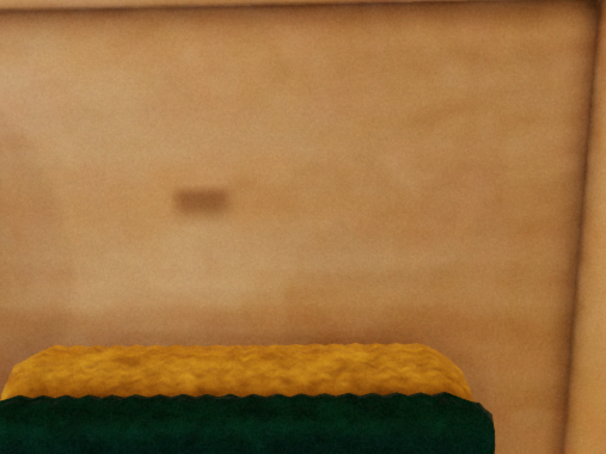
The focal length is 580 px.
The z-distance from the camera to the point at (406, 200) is 4.1 inches.
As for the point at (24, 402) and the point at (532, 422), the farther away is the point at (532, 422).
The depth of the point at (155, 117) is 3.9 inches.
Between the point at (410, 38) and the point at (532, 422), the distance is 2.9 inches.
